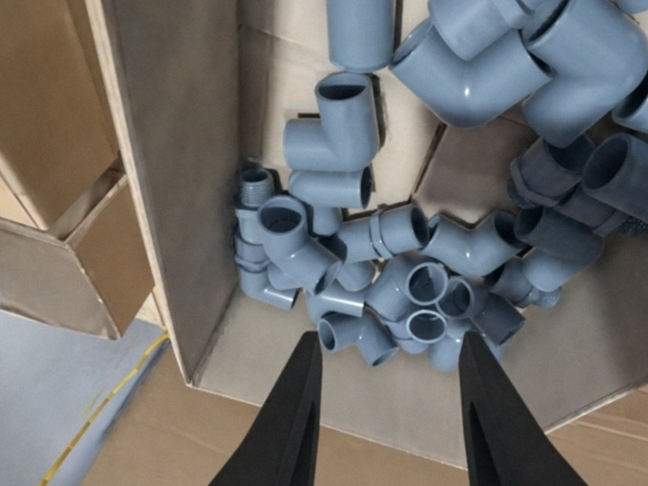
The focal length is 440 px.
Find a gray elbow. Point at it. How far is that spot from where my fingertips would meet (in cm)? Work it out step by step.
Where the fingertips would meet: at (391, 344), depth ≈ 10.9 cm
Gray elbow: at (307, 147), depth ≈ 21.5 cm
Forward = object depth − fingertip depth = 21.5 − 10.9 = 10.6 cm
Right of the fingertips ≈ -3.8 cm
Down from the fingertips ≈ -7.2 cm
Straight-line distance = √(forward² + right² + down²) = √(10.6² + (-3.8)² + (-7.2)²) = 13.4 cm
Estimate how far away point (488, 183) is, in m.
0.240
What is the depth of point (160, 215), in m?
0.176
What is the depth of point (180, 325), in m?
0.251
